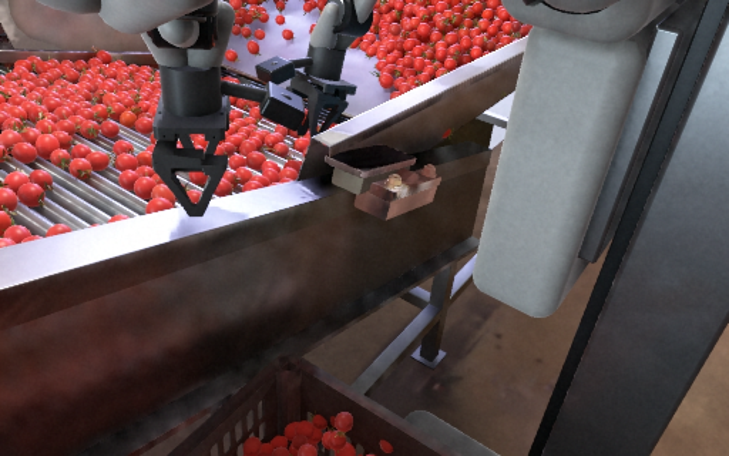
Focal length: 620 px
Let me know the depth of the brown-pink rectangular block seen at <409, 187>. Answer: 887 mm
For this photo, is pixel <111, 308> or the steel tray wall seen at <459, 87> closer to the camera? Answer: Pixel <111, 308>
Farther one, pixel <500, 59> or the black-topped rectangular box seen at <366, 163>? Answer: Pixel <500, 59>
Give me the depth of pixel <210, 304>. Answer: 717 mm
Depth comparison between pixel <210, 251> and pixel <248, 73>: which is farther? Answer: Pixel <248, 73>
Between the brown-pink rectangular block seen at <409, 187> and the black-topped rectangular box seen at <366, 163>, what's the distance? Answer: 77 mm
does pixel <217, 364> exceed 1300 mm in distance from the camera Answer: No
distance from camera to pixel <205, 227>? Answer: 663 mm
